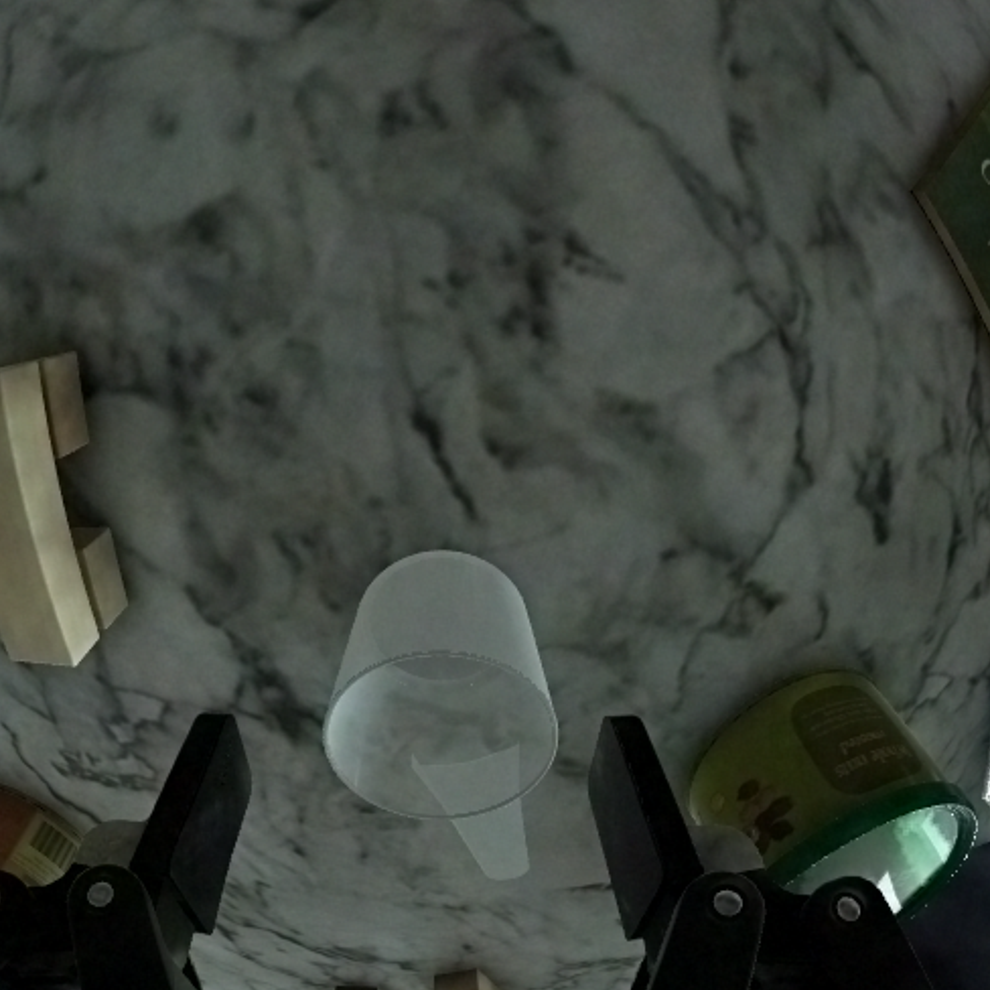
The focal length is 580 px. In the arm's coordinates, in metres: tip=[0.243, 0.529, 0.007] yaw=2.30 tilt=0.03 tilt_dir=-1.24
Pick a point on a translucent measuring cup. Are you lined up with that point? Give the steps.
Translucent measuring cup: at (451, 717)
Spot straight below the gripper: (424, 616)
Offset right in the image ≈ 0.008 m
Offset up in the image ≈ -0.024 m
Image right, in the arm's axes = (cos(yaw), sin(yaw)) = (cos(2.30), sin(2.30)) = (-0.666, 0.746)
Image up, in the arm's axes = (-sin(yaw), cos(yaw)) = (-0.746, -0.666)
Move = offset right · image right + offset up · image up = 0.008 · (-0.666, 0.746) + (-0.024) · (-0.746, -0.666) = (0.013, 0.022) m
Target = tip + move = (0.243, 0.529) + (0.013, 0.022) = (0.256, 0.551) m
Length of the move = √(0.013² + 0.022²) = 0.026 m
Lined up (within 0.02 m)? 0.026 ≥ 0.02, so no
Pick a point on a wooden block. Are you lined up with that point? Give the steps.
Wooden block: at (59, 410)
Spot straight below the gripper: (424, 616)
Offset right in the image ≈ -0.088 m
Offset up in the image ≈ 0.061 m
Image right, in the arm's axes = (cos(yaw), sin(yaw)) = (cos(2.30), sin(2.30)) = (-0.666, 0.746)
Image up, in the arm's axes = (-sin(yaw), cos(yaw)) = (-0.746, -0.666)
Move = offset right · image right + offset up · image up = -0.088 · (-0.666, 0.746) + 0.061 · (-0.746, -0.666) = (0.013, -0.106) m
Target = tip + move = (0.243, 0.529) + (0.013, -0.106) = (0.256, 0.423) m
Length of the move = √(0.013² + (-0.106)²) = 0.107 m
Lined up (within 0.02 m)? 0.107 ≥ 0.02, so no
